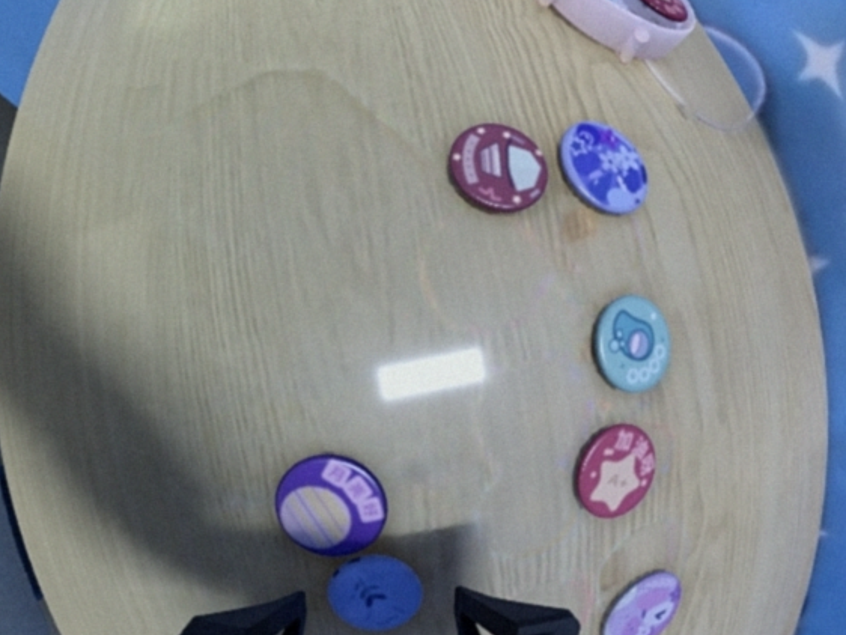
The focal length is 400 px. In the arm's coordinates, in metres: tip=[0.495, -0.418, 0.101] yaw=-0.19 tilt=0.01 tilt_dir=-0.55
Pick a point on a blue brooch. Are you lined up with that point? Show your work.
Blue brooch: at (628, 340)
Spot straight below the gripper: (379, 594)
Error right in the picture ≈ 0.123 m
Error up in the picture ≈ 0.119 m
Picture right, in the arm's axes = (cos(yaw), sin(yaw)) = (cos(-0.19), sin(-0.19)) = (0.982, -0.189)
Picture up, in the arm's axes = (-sin(yaw), cos(yaw)) = (0.189, 0.982)
Move = error right × picture right + error up × picture up = 0.123 × (0.982, -0.189) + 0.119 × (0.189, 0.982) = (0.143, 0.094) m
Target = tip + move = (0.495, -0.418) + (0.143, 0.094) = (0.638, -0.324) m
Length of the move = √(0.143² + 0.094²) = 0.171 m
Lined up (within 0.02 m)? 0.171 ≥ 0.02, so no
